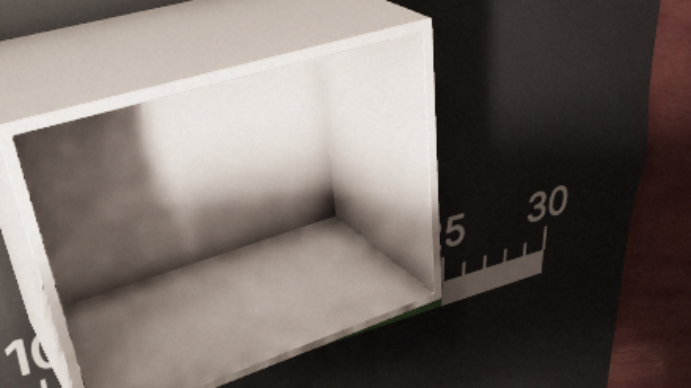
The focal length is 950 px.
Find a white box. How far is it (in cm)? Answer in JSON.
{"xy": [126, 176], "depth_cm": 28.1}
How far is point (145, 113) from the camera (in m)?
0.275
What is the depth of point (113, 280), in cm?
29.3
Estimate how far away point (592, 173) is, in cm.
38.8
